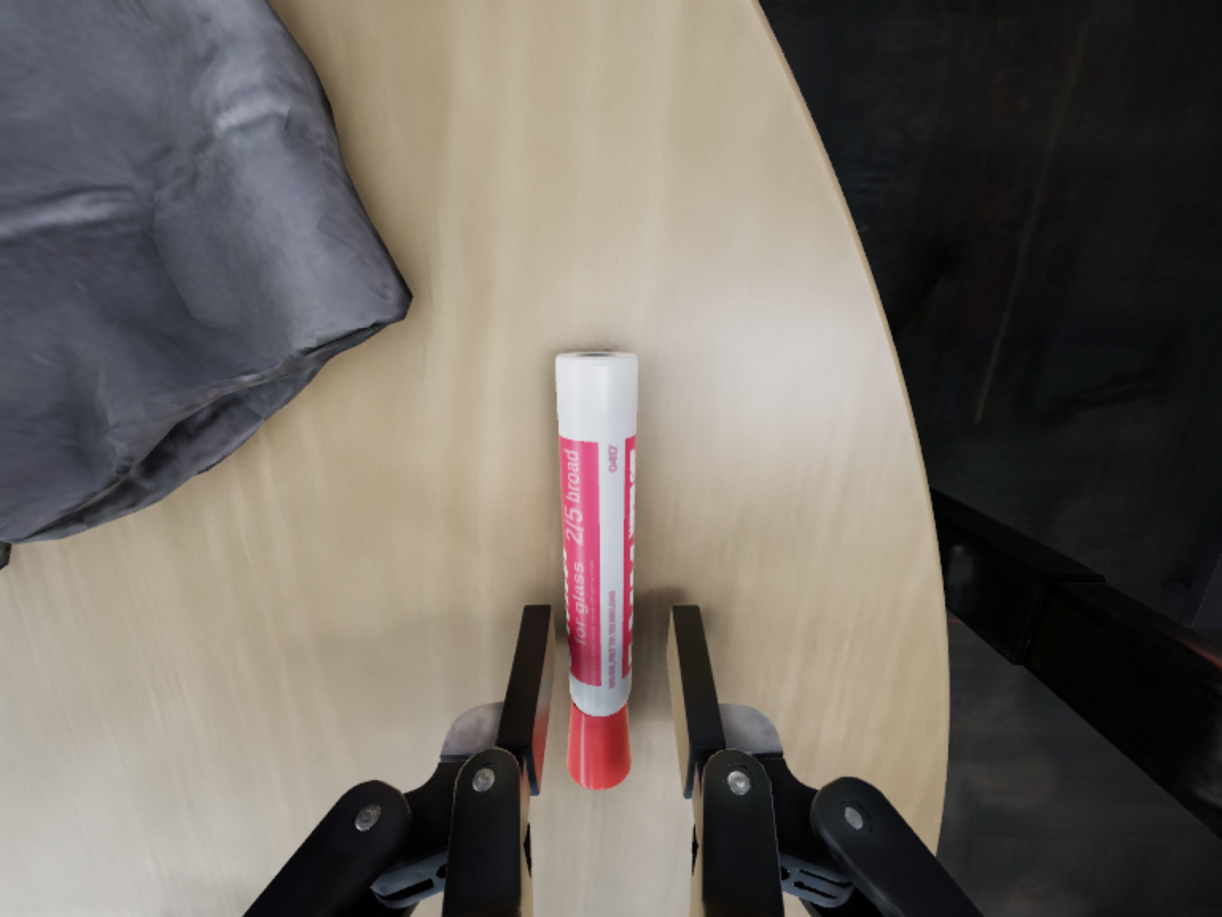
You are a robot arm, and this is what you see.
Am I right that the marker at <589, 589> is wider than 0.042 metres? No
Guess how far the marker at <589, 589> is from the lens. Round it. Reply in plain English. Maybe 0.11 metres.
